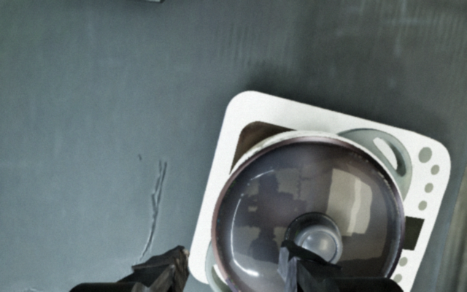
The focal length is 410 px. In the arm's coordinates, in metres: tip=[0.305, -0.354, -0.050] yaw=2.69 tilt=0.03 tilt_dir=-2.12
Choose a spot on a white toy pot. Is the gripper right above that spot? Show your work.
White toy pot: at (400, 151)
Where the gripper would land: (233, 222)
Error right in the picture ≈ 0.103 m
Error up in the picture ≈ 0.038 m
Picture right, in the arm's axes = (cos(yaw), sin(yaw)) = (cos(2.69), sin(2.69)) = (-0.900, 0.436)
Picture up, in the arm's axes = (-sin(yaw), cos(yaw)) = (-0.436, -0.900)
Move = error right × picture right + error up × picture up = 0.103 × (-0.900, 0.436) + 0.038 × (-0.436, -0.900) = (-0.109, 0.011) m
Target = tip + move = (0.305, -0.354) + (-0.109, 0.011) = (0.196, -0.343) m
Length of the move = √((-0.109)² + 0.011²) = 0.110 m
Lined up (within 0.02 m)? 0.110 ≥ 0.02, so no
